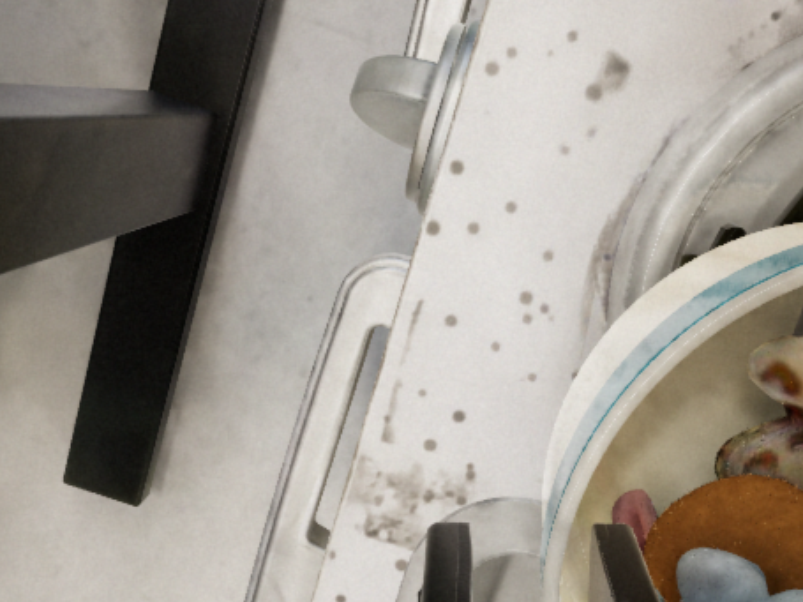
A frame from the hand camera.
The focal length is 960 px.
### How far is the surface at (424, 184) from where the picture was taken?
roughly 253 mm

### How far is the surface at (378, 380) from where the picture was taken?
roughly 236 mm

### In its own camera frame, must the tool tip rise or drop to point straight at the surface at (424, 184)?
up

### What's the end-effector-frame vertical offset between the gripper's line and the surface at (378, 380)?
9 mm up

